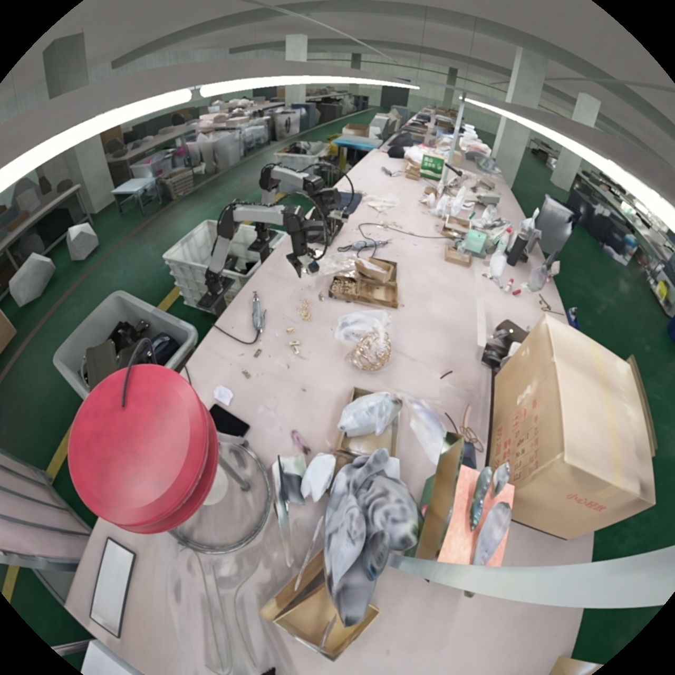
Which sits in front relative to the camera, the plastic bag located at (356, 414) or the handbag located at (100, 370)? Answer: The plastic bag, it seems.
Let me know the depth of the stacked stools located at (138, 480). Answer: The camera is 12.8 inches from the stacked stools located at (138, 480).
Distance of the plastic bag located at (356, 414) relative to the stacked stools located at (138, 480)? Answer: Approximately 23.6 inches.
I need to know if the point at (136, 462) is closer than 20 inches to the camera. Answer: yep
